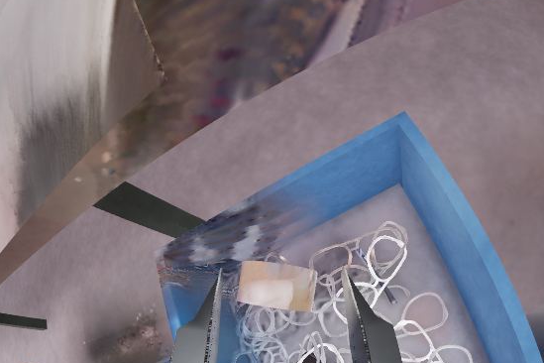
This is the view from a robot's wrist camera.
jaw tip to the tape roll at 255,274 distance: 25.0 cm
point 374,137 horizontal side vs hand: right
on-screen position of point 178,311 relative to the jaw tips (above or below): below
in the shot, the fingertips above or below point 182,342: above
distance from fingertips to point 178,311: 34.1 cm
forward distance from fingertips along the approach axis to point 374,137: 25.7 cm
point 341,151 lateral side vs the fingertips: right
